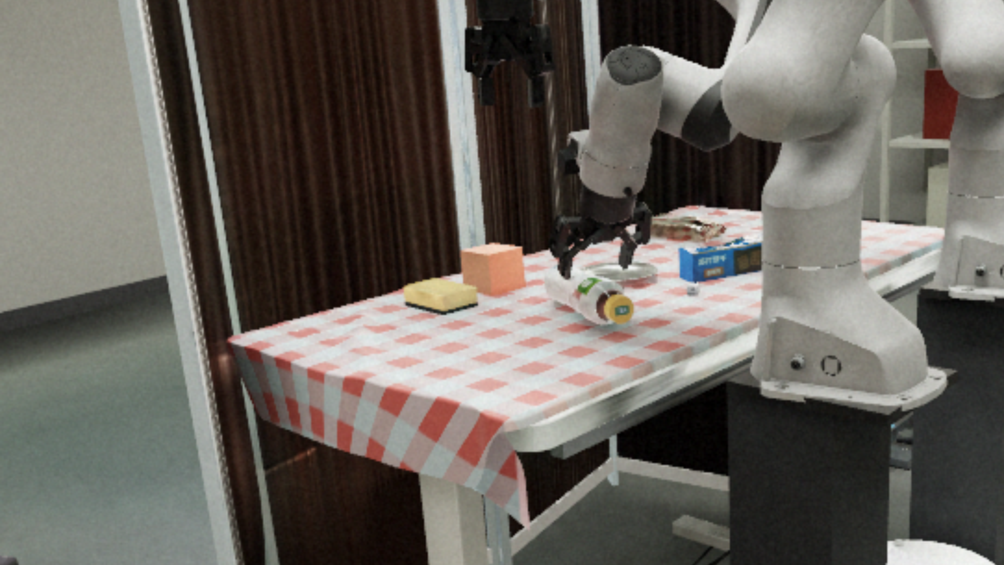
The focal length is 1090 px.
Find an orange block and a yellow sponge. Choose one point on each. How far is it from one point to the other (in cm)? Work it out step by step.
Orange block: at (482, 271), depth ~ 175.7 cm
Yellow sponge: at (460, 297), depth ~ 167.0 cm
Difference in the image plane ~ 5.3 cm
Depth difference = 175.7 - 167.0 = 8.7 cm
Distance = sqrt(difference in the image plane**2 + depth difference**2) = sqrt(5.3**2 + 8.7**2) = 10.2 cm
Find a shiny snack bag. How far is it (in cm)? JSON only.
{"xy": [704, 228], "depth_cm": 204.7}
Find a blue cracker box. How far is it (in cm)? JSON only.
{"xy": [723, 262], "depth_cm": 177.9}
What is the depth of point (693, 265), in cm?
175.5
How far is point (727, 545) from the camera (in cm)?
239.1
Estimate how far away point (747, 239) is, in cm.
181.7
